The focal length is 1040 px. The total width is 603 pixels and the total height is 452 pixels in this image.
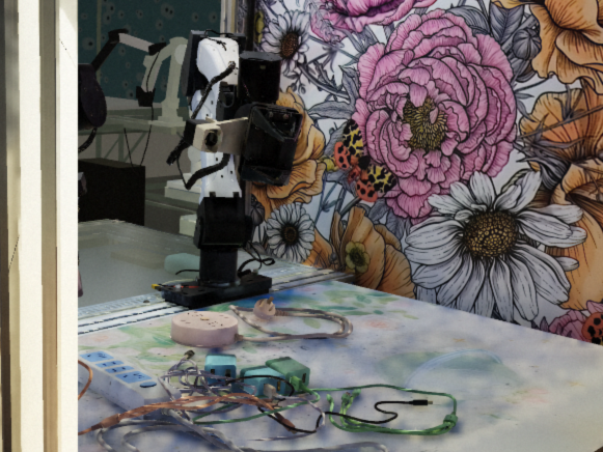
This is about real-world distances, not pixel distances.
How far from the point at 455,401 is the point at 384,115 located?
2.444ft

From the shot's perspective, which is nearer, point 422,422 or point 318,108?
point 422,422

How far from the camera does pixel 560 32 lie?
1.632 metres

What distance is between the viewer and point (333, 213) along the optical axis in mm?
1969

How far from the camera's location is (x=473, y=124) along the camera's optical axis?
175.1 centimetres

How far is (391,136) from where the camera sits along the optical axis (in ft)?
6.118

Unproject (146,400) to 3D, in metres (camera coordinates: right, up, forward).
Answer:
(-0.174, -0.196, 1.163)

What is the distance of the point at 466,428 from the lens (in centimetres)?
120.0

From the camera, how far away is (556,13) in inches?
64.33

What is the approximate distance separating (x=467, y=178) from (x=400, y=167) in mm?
140

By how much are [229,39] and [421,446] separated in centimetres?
83.2

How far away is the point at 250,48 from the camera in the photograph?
2068 millimetres

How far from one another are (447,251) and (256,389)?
26.25 inches

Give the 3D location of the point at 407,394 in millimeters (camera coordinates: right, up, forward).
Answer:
(133, -212, 1305)

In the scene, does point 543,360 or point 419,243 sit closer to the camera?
point 543,360

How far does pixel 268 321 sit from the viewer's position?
1600mm

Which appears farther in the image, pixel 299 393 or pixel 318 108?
pixel 318 108
